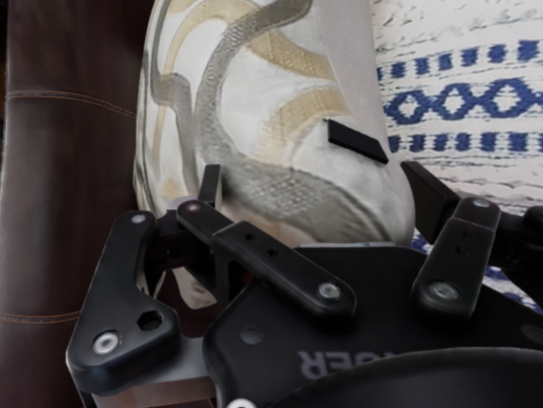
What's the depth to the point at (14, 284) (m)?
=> Depth: 0.329 metres.
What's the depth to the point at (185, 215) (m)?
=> Depth: 0.108 metres.
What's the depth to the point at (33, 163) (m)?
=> Depth: 0.333 metres.
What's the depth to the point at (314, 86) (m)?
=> Depth: 0.150 metres.
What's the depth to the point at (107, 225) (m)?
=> Depth: 0.396 metres.
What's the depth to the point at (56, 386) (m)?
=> Depth: 0.341 metres.
